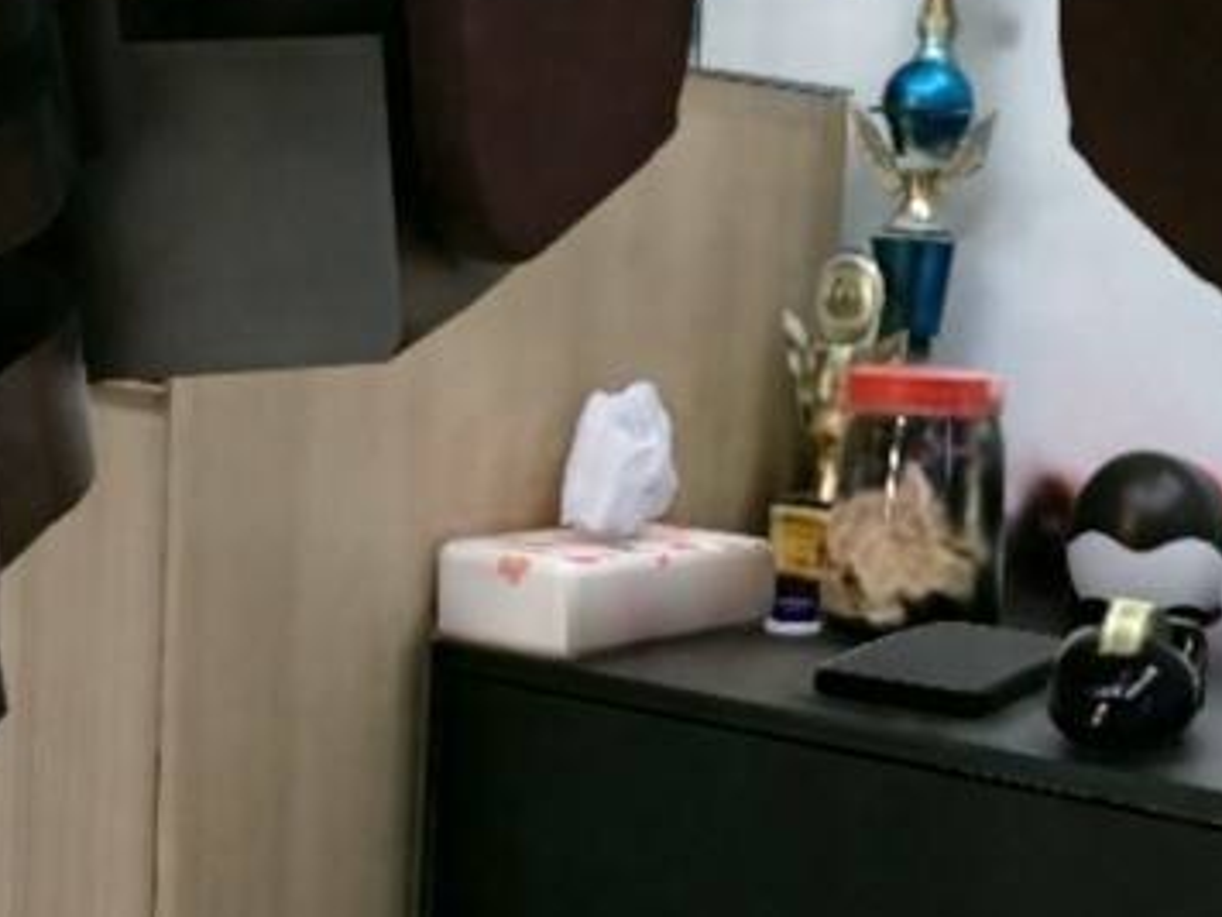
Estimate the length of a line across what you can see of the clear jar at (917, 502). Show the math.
Physical size ≈ 10.6 cm
Endpoints: (831, 499), (1005, 507)
Apparent size = √((1005 - 831)² + (507 - 499)²) = 174 px
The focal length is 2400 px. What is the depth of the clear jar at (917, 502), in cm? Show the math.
Distance from the camera = focal length · physical size / apparent size = 2400 · 10.6 / 174 = 146.2 cm
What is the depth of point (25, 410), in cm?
9.4
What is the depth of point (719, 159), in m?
1.546
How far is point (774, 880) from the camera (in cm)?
125.5
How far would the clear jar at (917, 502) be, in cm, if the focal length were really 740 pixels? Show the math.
Distance from the camera = focal length · physical size / apparent size = 740 · 10.6 / 174 = 45.1 cm
